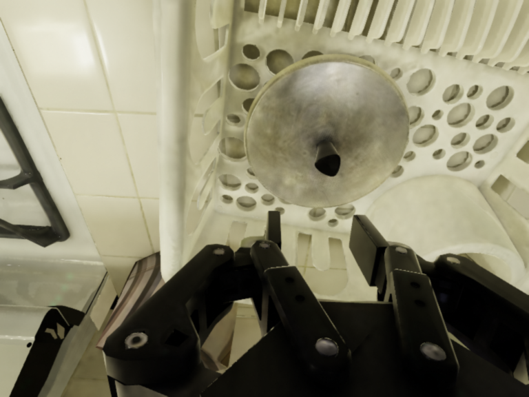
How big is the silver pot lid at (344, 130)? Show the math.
True size ≈ 15.0 cm
Edge pixels: (243, 130), (408, 130)
Size in the image = 408 - 243 = 165 px
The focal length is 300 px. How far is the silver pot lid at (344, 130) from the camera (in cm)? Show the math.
Distance from the camera = focal length × true size / size in the image = 300 × 15.0 / 165 = 27.3 cm
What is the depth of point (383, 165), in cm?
29.0
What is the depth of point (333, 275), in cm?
44.1
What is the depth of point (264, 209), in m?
0.358
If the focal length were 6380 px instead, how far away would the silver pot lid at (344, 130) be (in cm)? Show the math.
Distance from the camera = focal length × true size / size in the image = 6380 × 15.0 / 165 = 580.0 cm
